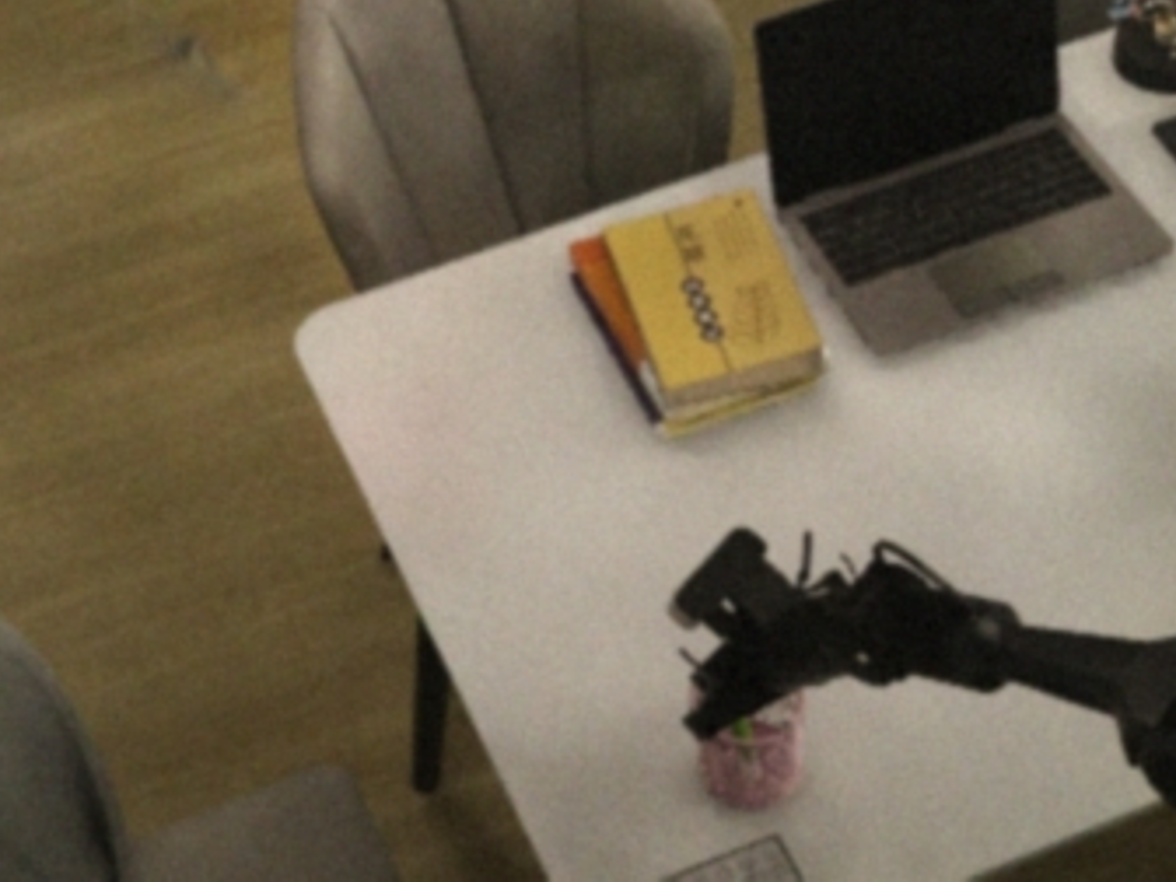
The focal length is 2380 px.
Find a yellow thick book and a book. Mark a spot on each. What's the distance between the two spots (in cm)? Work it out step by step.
Yellow thick book: pixel (684, 267), depth ~ 209.4 cm
Book: pixel (596, 274), depth ~ 213.8 cm
Offset across the image ~ 7.4 cm
Depth offset = 213.8 - 209.4 = 4.4 cm
Straight-line distance = sqrt(offset across the image**2 + depth offset**2) = sqrt(7.4**2 + 4.4**2) = 8.6 cm
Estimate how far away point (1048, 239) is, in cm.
213.3
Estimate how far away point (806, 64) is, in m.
2.122
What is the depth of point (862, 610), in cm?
149.9
